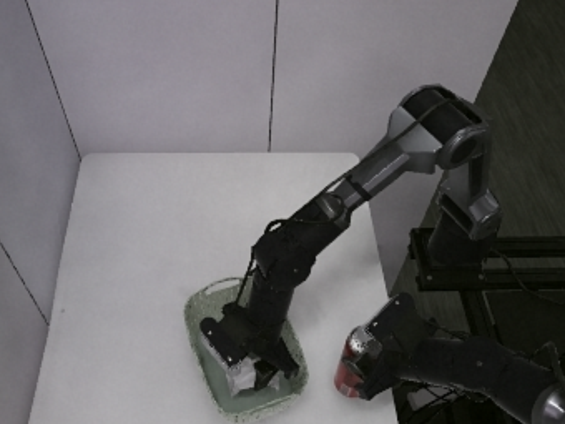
- sensor-to-spot at x=85, y=359 distance: 878 mm.
- distance camera to the spot at x=90, y=188: 1104 mm.
- lens-to-spot at x=299, y=12 distance: 943 mm.
- the spot at x=329, y=320 depth estimate: 956 mm.
